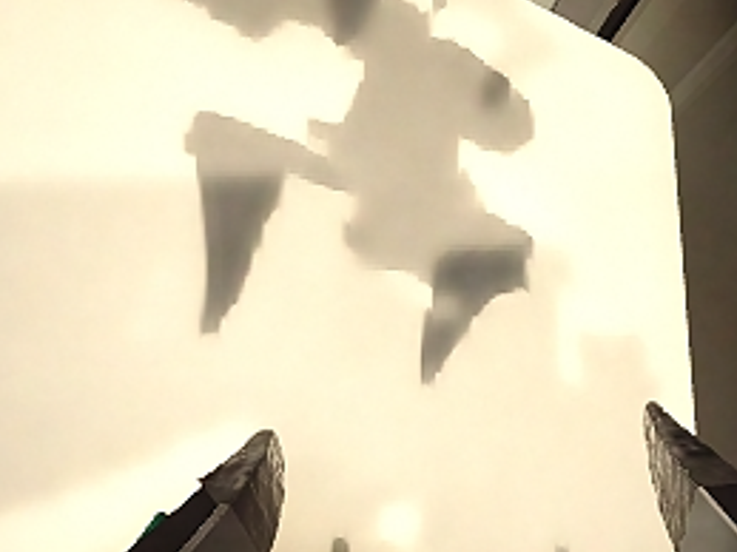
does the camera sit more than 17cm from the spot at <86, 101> Yes.
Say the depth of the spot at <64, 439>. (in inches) Approx. 8in.
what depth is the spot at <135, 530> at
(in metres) Approx. 0.18m.
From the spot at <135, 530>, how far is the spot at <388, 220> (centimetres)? Approx. 17cm.
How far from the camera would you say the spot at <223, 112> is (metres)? Approx. 0.26m.
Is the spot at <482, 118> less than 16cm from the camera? No.
